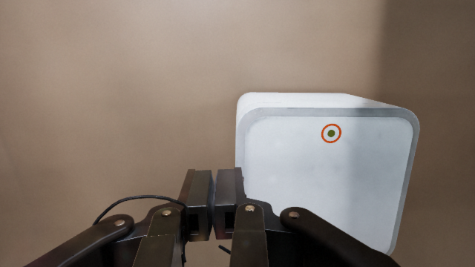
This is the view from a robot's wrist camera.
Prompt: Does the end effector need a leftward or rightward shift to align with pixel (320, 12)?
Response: Right.

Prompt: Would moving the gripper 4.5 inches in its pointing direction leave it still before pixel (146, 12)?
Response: Yes.

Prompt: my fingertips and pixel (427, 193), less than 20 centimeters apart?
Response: No.

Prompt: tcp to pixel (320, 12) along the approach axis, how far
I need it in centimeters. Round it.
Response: About 16 centimeters.

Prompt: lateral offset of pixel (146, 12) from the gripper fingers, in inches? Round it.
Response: Left 3 inches.

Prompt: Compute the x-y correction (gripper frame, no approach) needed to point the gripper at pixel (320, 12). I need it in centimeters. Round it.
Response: Right 11 centimeters, up 13 centimeters.

